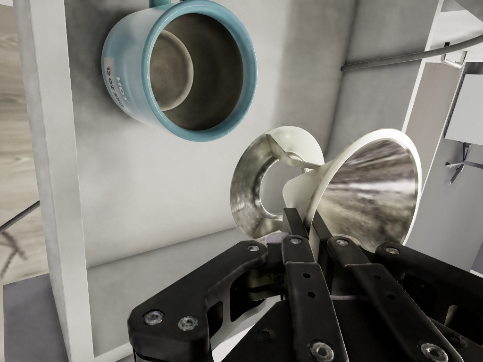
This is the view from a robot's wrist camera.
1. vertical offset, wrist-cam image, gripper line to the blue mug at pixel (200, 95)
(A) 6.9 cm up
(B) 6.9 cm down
A
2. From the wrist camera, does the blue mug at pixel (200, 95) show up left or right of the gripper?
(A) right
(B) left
B
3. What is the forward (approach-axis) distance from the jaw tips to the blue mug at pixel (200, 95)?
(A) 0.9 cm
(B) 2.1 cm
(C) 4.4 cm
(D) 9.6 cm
D
